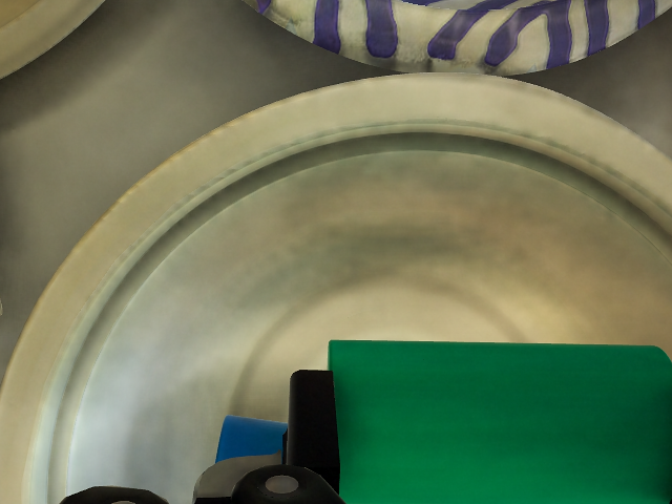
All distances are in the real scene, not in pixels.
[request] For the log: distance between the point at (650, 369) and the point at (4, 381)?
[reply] Around 111 mm.
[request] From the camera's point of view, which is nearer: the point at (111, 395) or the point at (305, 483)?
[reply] The point at (305, 483) is closest.
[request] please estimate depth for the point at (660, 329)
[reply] Roughly 199 mm from the viewpoint.
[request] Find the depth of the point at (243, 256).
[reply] Roughly 208 mm from the viewpoint.
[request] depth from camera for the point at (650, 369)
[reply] The depth is 163 mm.
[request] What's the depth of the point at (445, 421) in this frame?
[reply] 157 mm or so.
